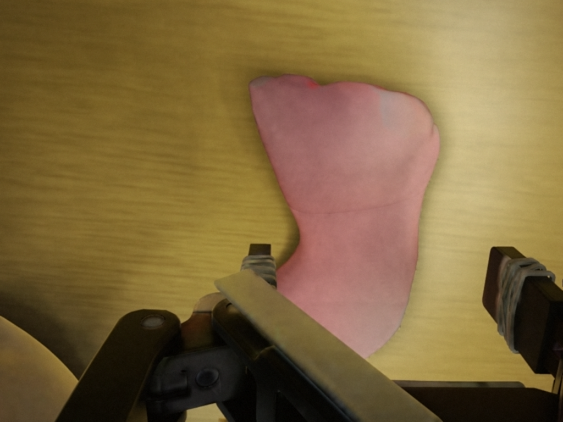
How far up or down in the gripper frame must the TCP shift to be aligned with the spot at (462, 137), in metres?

Shift 0.030 metres up.

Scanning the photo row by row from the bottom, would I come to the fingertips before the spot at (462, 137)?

Yes.

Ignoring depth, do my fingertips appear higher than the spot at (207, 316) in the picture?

Yes.

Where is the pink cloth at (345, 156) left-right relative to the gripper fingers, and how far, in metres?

Close to 0.006 metres to the left.

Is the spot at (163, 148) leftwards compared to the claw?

Yes

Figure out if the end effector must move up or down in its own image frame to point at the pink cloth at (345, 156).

The answer is up.

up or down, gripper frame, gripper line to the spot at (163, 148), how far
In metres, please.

Shift 0.026 metres up to line up.

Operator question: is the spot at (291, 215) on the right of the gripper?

No

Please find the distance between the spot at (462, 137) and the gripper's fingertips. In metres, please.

Around 0.090 metres to the spot at (462, 137).

